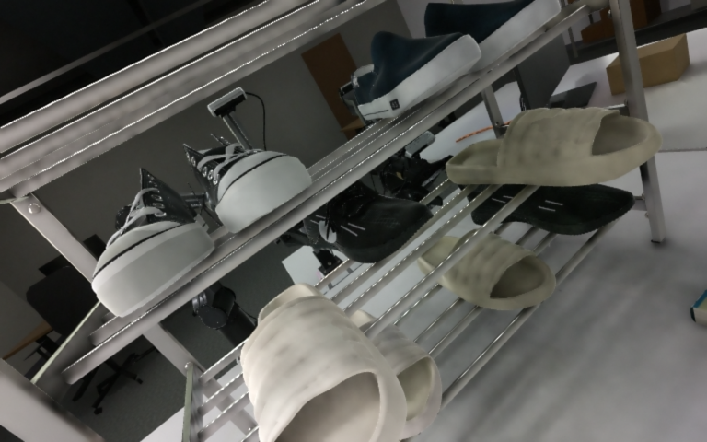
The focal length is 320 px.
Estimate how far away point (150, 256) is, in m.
0.224
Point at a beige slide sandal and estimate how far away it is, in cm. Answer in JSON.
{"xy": [523, 153], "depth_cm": 37.3}
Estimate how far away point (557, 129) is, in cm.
35.0
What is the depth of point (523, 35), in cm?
34.0
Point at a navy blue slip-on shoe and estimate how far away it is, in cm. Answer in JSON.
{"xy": [404, 70], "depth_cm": 34.4}
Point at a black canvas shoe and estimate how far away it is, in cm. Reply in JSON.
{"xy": [230, 179], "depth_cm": 25.0}
